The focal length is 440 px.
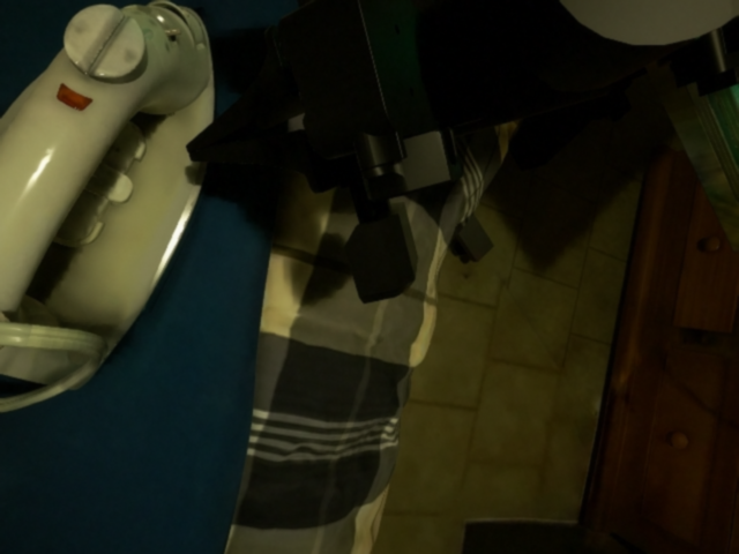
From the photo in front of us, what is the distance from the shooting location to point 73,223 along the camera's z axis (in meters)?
0.227

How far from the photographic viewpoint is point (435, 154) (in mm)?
145

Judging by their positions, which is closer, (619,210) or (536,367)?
(536,367)

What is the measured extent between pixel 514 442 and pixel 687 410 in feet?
1.609

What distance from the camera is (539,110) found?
19.4 centimetres

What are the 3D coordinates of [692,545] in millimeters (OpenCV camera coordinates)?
(857, 713, 1156)

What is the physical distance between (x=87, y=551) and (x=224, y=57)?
1.124ft

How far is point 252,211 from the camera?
12.66 inches

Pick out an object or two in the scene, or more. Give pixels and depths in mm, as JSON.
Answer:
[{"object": "chest drawer", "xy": [669, 507], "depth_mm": 1226}, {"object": "iron cable", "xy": [83, 341], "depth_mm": 150}]

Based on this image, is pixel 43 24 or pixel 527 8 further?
pixel 43 24

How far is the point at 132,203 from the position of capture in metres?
0.249

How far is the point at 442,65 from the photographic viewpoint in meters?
0.177

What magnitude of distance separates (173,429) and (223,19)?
0.954ft

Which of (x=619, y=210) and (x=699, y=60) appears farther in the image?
(x=619, y=210)

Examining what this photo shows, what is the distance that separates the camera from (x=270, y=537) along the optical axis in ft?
1.153

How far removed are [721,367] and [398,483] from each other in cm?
94.0

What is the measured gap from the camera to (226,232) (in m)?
0.314

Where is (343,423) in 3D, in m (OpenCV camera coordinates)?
(-0.023, 0.127, 0.378)
